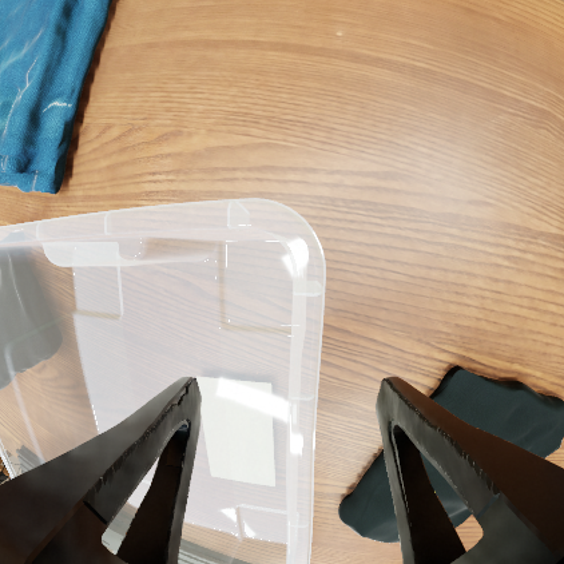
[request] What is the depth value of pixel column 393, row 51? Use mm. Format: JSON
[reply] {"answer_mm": 207}
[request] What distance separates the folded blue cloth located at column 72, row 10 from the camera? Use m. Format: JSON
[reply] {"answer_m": 0.21}
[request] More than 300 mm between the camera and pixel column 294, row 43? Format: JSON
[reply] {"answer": false}
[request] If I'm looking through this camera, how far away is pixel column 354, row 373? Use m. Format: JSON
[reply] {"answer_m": 0.26}
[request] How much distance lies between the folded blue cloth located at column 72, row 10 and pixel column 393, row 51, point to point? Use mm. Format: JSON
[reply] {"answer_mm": 324}
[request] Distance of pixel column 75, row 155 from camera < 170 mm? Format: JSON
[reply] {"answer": false}
